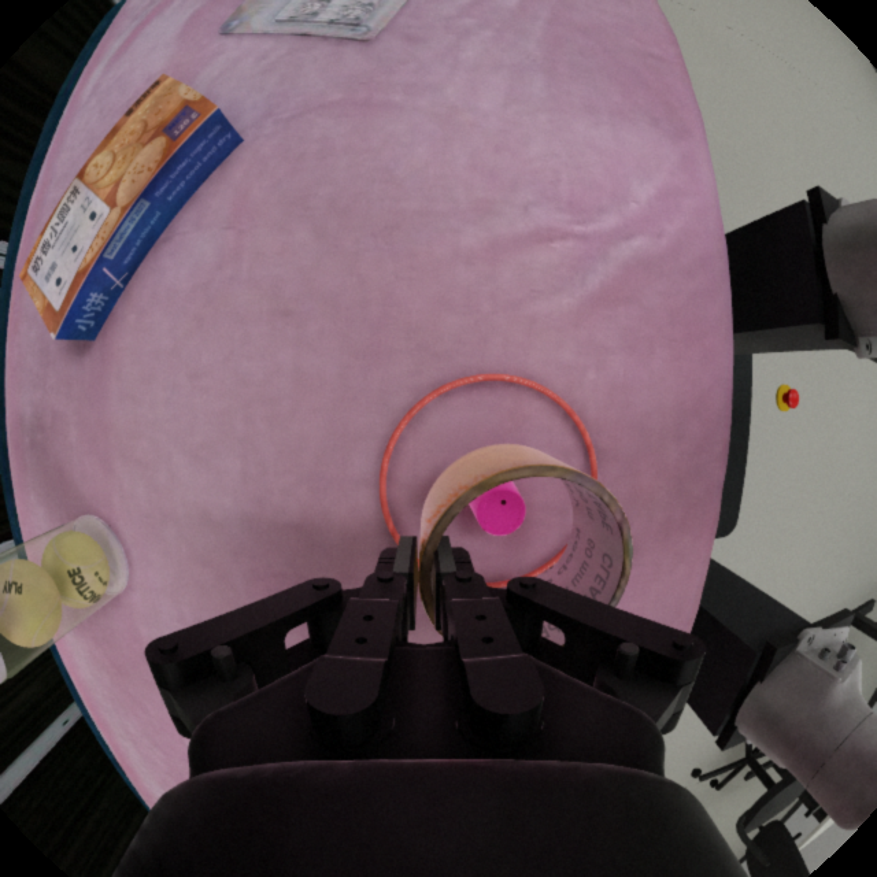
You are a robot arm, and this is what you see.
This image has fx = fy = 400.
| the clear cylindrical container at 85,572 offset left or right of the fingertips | 257 millimetres left |
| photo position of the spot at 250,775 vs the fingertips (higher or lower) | lower |
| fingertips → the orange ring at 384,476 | 105 millimetres |
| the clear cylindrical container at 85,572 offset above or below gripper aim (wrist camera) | 56 millimetres down |
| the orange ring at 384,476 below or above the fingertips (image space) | above |
